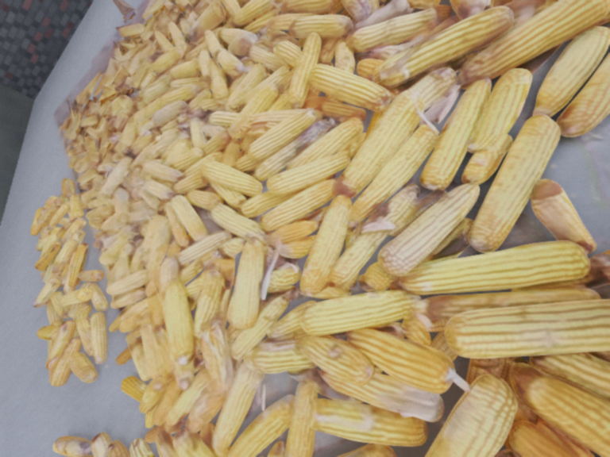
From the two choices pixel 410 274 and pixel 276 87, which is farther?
pixel 276 87

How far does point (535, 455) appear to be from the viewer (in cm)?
27.0

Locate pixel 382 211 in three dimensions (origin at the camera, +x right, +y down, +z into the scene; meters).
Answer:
(0.131, -0.029, 0.462)

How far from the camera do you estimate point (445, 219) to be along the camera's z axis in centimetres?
40.1

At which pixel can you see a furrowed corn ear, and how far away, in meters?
[494,57], 0.426 meters

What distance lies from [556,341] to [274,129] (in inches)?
22.74

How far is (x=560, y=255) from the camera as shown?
320 mm

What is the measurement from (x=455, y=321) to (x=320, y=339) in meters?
0.201

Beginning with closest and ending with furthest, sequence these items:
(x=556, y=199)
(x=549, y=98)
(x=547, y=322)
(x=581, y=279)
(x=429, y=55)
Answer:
(x=547, y=322)
(x=581, y=279)
(x=556, y=199)
(x=549, y=98)
(x=429, y=55)

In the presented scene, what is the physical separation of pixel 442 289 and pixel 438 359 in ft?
0.315

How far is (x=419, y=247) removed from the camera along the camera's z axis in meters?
0.398

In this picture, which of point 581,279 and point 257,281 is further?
point 257,281

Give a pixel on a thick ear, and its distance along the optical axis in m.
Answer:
(476,328), 0.315 m

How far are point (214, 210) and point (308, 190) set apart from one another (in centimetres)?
29.5

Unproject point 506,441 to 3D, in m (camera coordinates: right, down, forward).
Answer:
(0.235, 0.249, 0.319)

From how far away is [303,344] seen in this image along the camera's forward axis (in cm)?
44.8

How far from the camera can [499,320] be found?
1.014 ft

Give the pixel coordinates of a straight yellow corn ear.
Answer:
(516,265)

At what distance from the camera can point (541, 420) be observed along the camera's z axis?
0.298 meters

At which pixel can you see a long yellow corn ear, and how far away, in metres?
[532, 163], 0.366 metres

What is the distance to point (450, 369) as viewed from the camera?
1.086 feet
